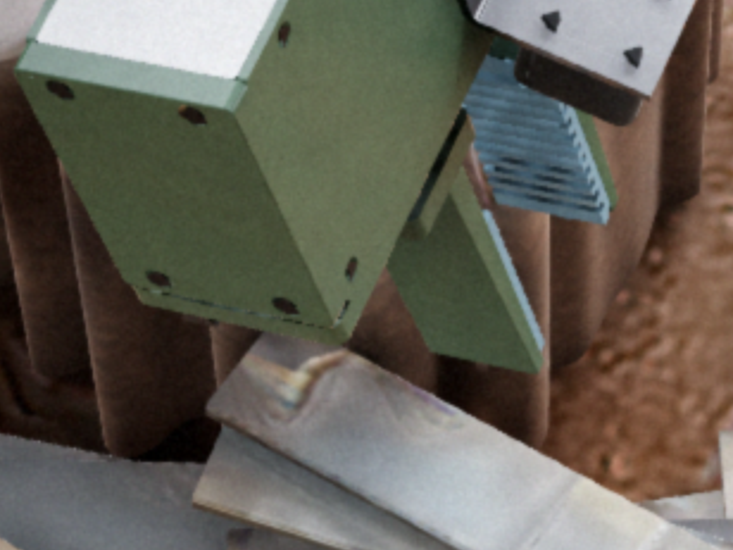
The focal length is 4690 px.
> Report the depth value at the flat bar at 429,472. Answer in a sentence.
The depth is 104.4 centimetres.
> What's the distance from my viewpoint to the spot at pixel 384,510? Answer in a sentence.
That's 104.1 centimetres.
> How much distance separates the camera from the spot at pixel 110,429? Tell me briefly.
Depth: 112.8 centimetres.
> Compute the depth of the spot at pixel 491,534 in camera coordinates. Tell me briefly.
About 103.5 centimetres.
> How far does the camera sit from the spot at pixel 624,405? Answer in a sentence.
The camera is 113.9 centimetres from the spot at pixel 624,405.
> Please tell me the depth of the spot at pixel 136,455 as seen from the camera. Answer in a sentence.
It's 113.8 centimetres away.
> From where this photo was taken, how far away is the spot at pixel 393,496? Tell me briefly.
Estimated at 103.9 centimetres.
